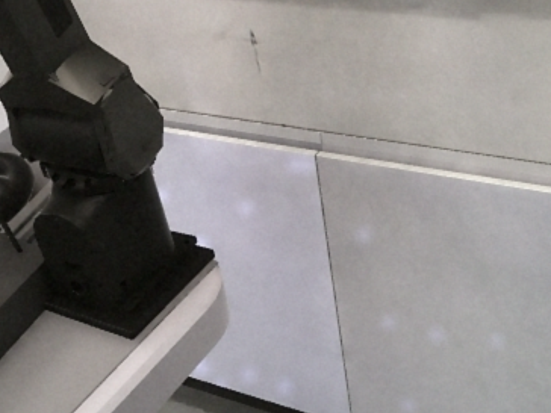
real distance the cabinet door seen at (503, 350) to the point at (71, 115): 722 mm.
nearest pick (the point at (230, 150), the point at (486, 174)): The point at (486, 174).
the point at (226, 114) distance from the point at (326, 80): 166 mm.
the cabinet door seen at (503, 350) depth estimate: 1135 mm.
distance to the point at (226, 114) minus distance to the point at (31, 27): 604 mm.
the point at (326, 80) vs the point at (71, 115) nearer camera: The point at (71, 115).
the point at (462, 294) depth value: 1116 mm.
